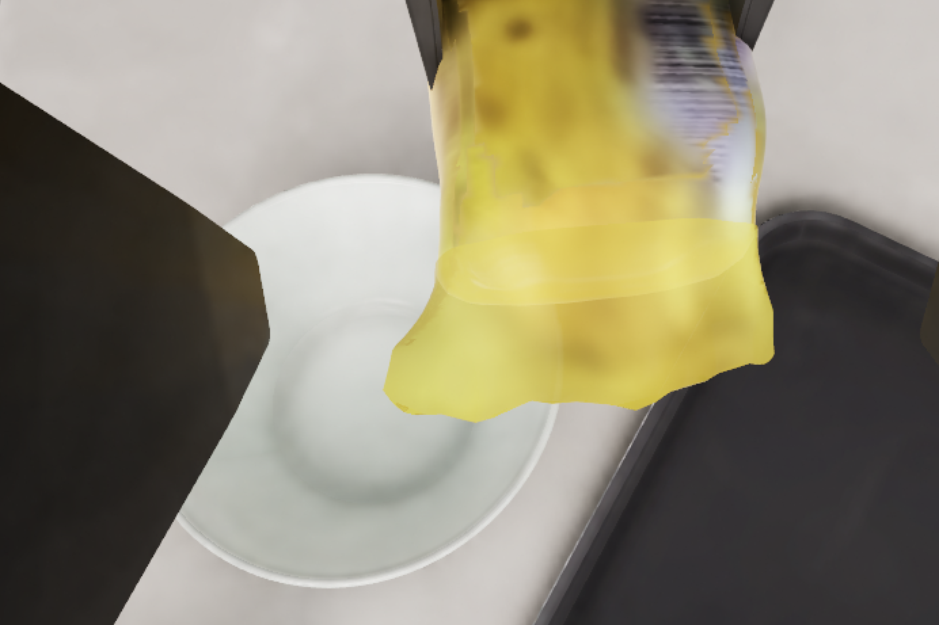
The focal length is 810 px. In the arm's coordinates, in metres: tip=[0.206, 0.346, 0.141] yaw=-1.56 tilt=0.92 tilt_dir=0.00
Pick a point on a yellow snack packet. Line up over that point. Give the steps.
Yellow snack packet: pixel (599, 60)
Spot straight below the gripper: (573, 391)
Error right in the image ≈ 0.007 m
Error up in the image ≈ 0.060 m
Image right, in the arm's axes = (cos(yaw), sin(yaw)) = (cos(-1.56), sin(-1.56)) = (0.011, -1.000)
Image up, in the arm's axes = (-sin(yaw), cos(yaw)) = (1.000, 0.011)
Move = error right × image right + error up × image up = 0.007 × (0.011, -1.000) + 0.060 × (1.000, 0.011) = (0.060, -0.006) m
New position = tip + move = (0.206, 0.346) + (0.060, -0.006) = (0.266, 0.340) m
Distance to move = √(0.060² + (-0.006)²) = 0.060 m
Lined up before moving (within 0.02 m)? 0.060 ≥ 0.02, so no
